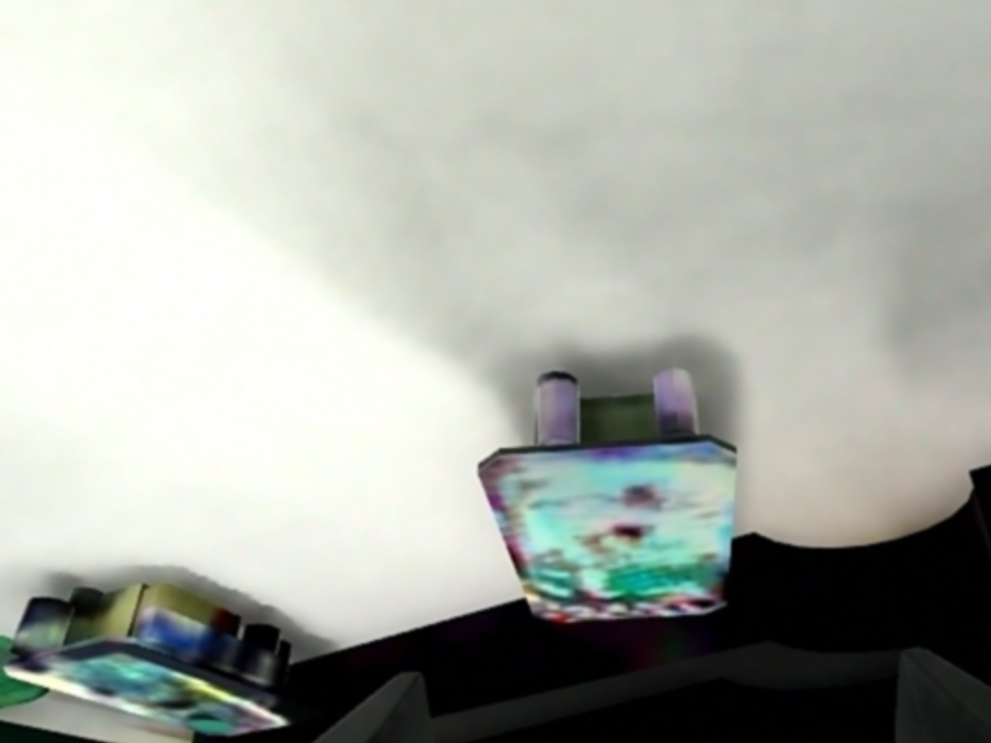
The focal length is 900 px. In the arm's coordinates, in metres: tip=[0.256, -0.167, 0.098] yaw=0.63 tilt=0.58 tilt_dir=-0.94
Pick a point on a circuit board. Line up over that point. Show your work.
Circuit board: pixel (173, 657)
Spot straight below the gripper: (646, 457)
Error right in the picture ≈ -0.102 m
Error up in the picture ≈ -0.074 m
Picture right, in the arm's axes = (cos(yaw), sin(yaw)) = (cos(0.63), sin(0.63)) = (0.808, 0.589)
Picture up, in the arm's axes = (-sin(yaw), cos(yaw)) = (-0.589, 0.808)
Move = error right × picture right + error up × picture up = -0.102 × (0.808, 0.589) + (-0.074) × (-0.589, 0.808) = (-0.039, -0.120) m
New position = tip + move = (0.256, -0.167) + (-0.039, -0.120) = (0.217, -0.287) m
Distance to move = √((-0.039)² + (-0.120)²) = 0.126 m
Lined up to begin with (within 0.02 m)? 0.126 ≥ 0.02, so no
